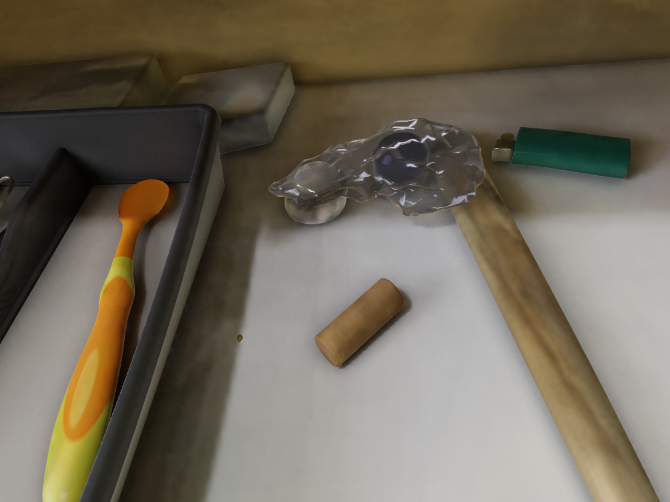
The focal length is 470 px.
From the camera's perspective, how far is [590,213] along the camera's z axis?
0.24m

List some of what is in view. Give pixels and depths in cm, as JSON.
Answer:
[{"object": "cork", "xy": [344, 330], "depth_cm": 19.6}, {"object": "green lighter", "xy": [572, 144], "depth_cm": 25.4}, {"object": "wooden rod", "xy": [565, 391], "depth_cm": 17.1}]

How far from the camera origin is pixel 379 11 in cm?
30.6

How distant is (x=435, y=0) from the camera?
298 mm

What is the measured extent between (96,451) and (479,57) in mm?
317

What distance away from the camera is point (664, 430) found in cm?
17.1

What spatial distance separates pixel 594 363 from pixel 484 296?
5.0 cm

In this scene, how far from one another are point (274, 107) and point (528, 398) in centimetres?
22.7

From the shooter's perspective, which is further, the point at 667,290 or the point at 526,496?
the point at 667,290

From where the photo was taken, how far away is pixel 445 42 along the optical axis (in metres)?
0.32

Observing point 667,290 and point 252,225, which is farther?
point 252,225

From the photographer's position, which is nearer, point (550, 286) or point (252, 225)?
point (550, 286)

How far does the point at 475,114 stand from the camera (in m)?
0.30

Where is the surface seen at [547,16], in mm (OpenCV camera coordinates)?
(133, -147, 300)

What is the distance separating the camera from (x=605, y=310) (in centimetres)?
20.4

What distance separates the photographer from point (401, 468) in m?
0.17

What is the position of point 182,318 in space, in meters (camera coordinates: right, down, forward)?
(-0.075, 0.033, 0.230)

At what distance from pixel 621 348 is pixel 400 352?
0.09m
